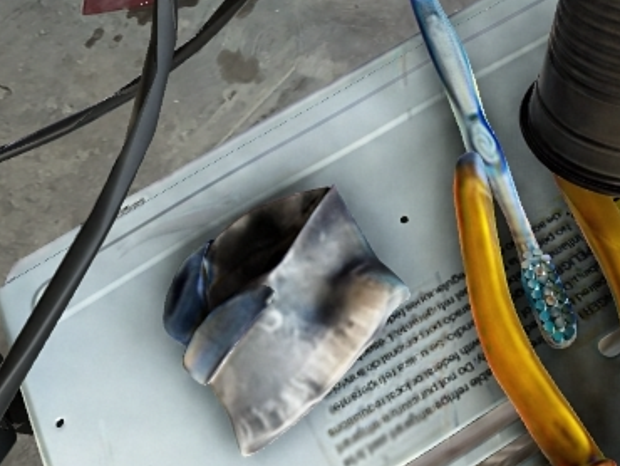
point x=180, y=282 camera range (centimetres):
29.1
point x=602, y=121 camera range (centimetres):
23.7
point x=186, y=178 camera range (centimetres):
32.6
